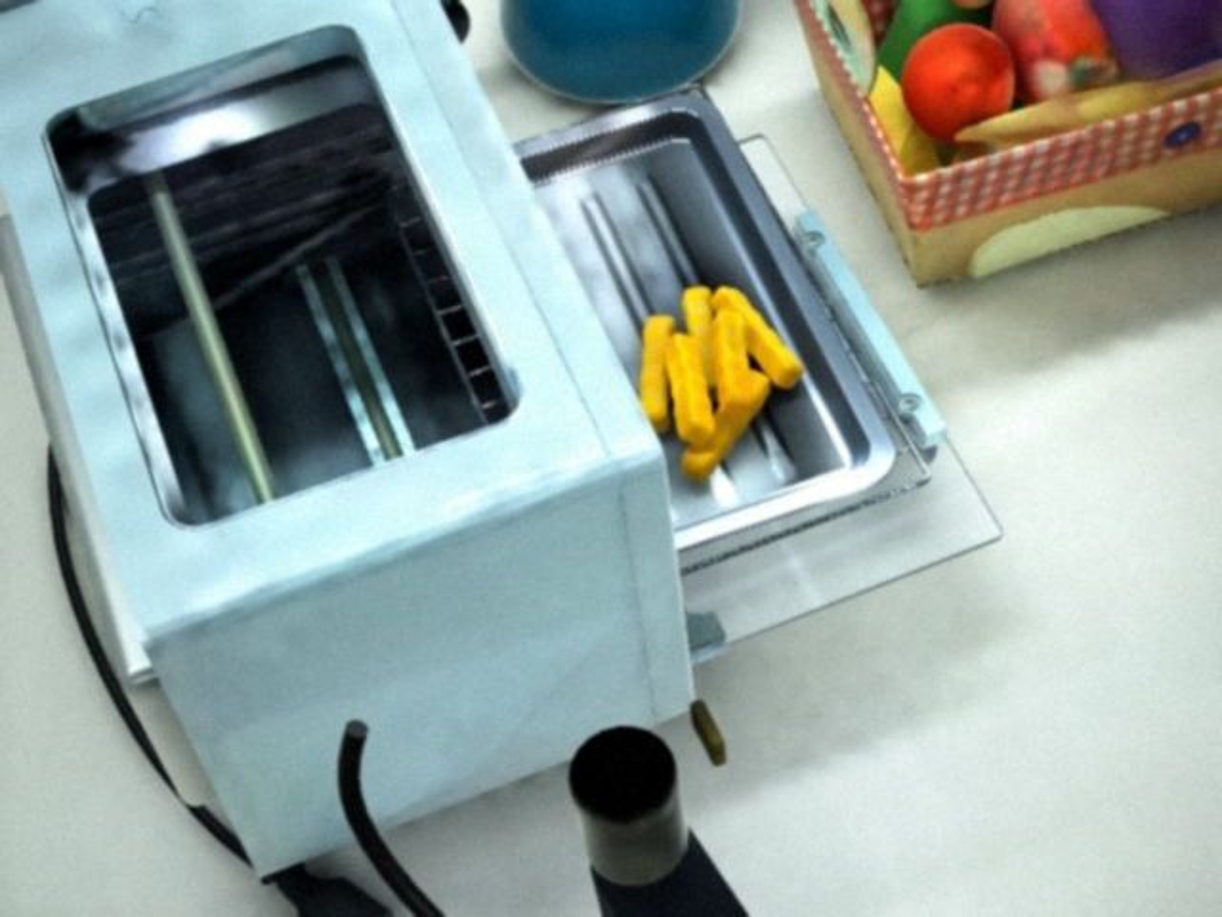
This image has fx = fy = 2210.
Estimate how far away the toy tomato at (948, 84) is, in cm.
100.6
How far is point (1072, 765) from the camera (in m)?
0.870
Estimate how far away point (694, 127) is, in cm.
95.0
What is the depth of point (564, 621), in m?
0.780
